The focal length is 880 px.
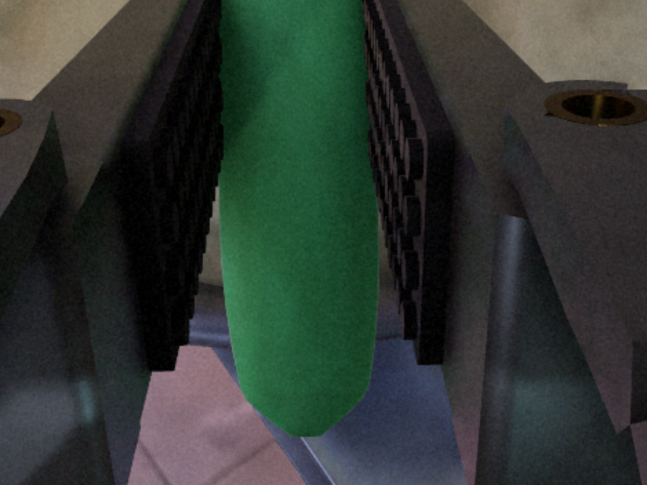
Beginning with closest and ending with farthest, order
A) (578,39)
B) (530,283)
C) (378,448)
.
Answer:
(530,283), (578,39), (378,448)

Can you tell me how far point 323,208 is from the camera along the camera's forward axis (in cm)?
10.6

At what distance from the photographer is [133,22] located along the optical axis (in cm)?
8.9

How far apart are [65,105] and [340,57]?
48 millimetres

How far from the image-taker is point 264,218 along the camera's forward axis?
10.7 centimetres

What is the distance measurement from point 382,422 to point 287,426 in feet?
0.483

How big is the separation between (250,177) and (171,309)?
0.038 m

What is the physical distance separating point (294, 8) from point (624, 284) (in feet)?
0.268

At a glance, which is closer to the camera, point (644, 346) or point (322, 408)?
point (644, 346)

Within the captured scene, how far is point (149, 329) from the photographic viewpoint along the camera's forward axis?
0.069m

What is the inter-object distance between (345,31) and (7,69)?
0.333 feet

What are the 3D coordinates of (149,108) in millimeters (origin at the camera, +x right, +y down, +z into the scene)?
(-14, -11, 69)

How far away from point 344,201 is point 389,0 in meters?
0.024

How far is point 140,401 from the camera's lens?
0.067m

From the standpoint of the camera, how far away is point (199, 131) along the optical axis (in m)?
0.085

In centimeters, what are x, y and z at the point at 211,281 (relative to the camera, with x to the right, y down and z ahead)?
(-2.4, 0.8, 18.7)

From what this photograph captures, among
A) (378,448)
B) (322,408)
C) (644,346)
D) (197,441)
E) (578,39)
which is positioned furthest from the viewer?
(197,441)

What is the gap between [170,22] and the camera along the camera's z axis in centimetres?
8.9

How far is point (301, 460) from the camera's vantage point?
0.271 metres

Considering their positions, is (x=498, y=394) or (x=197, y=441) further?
(x=197, y=441)

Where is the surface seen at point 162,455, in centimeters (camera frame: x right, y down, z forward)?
(-17.5, 23.0, 95.3)

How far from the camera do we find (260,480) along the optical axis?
3.132 ft

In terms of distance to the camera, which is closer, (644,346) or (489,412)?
(644,346)
